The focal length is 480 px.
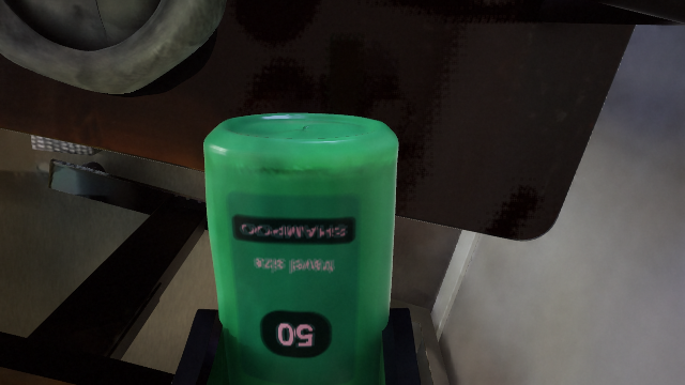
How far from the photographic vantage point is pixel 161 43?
0.141 meters

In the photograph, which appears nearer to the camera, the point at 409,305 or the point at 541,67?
the point at 541,67

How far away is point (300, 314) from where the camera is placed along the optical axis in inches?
3.91

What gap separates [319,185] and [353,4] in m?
0.252

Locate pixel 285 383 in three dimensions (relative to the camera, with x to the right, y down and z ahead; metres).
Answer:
(-0.013, 0.042, 0.107)

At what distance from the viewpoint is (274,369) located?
106 millimetres

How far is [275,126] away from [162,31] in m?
0.065

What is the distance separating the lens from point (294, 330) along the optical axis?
101 millimetres

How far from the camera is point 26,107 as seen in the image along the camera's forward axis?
0.338 m

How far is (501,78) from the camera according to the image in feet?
1.064

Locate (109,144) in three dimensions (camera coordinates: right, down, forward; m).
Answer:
(-0.166, -0.034, 0.346)

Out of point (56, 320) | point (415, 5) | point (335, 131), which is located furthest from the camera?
point (56, 320)

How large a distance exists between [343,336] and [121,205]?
1.077m

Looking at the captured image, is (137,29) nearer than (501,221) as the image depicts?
Yes

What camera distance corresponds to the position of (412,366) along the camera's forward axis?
0.326 ft

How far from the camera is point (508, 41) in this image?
1.037ft

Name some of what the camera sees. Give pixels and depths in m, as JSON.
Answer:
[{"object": "green shampoo bottle", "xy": [305, 320], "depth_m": 0.100}]

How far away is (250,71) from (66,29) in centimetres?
17.7
